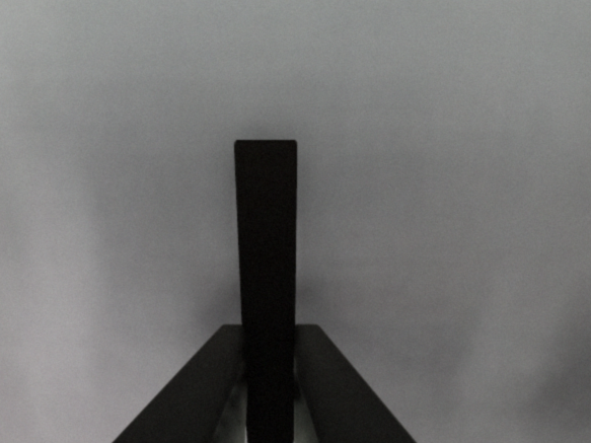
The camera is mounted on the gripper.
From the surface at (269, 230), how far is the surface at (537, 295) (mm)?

About 78 millimetres

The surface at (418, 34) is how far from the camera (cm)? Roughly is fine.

About 11 centimetres

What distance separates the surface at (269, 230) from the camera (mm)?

About 93 millimetres

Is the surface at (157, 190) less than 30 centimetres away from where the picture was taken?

Yes

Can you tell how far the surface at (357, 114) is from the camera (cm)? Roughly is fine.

About 12 centimetres

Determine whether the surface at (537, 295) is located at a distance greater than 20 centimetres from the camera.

No

